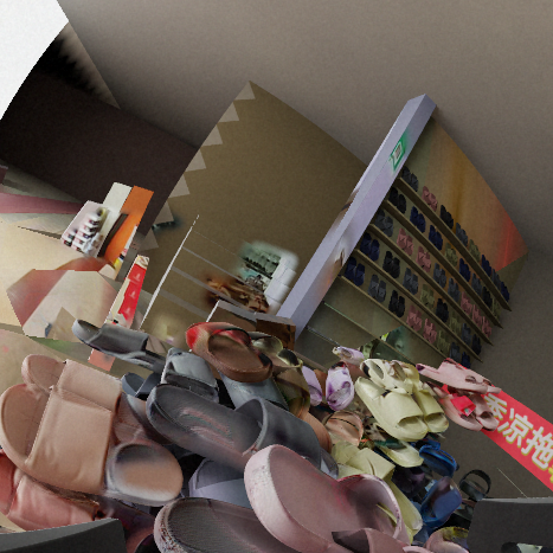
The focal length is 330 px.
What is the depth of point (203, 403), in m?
0.45
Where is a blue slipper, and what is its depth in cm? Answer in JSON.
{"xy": [437, 495], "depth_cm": 53.7}
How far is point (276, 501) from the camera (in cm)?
21.0
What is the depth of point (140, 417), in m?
0.39
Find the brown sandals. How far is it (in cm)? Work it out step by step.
Pixel: (216, 345)
Edges: (186, 339), (292, 369)
Size in the image = sqrt((292 - 186)^2 + (369 - 339)^2) = 110 px
Actual size: about 22.3 cm
Depth = focal length * actual size / size in the image = 330 * 22.3 / 110 = 66.9 cm
